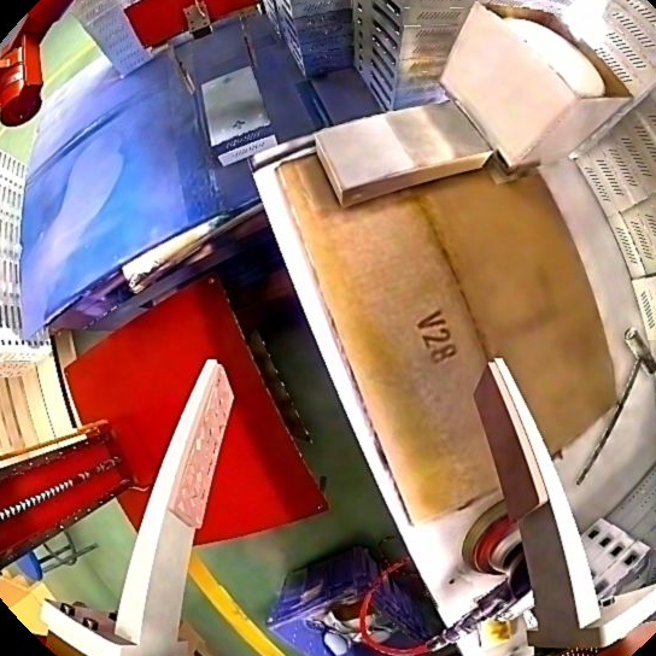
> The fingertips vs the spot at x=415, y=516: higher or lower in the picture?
higher
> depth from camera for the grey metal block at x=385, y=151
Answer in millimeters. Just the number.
255
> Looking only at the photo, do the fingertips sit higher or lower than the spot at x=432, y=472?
higher
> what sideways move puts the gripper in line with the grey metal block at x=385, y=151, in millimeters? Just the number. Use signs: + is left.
-34
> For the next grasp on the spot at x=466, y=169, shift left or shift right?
right
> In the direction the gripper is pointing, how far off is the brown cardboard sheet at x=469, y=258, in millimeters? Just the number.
193
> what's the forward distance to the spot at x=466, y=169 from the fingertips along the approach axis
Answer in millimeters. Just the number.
257
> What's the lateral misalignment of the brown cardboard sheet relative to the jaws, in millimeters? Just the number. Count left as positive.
-123
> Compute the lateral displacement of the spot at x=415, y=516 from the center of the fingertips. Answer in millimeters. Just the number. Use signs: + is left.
-70
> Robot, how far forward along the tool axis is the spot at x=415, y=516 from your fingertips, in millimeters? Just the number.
13
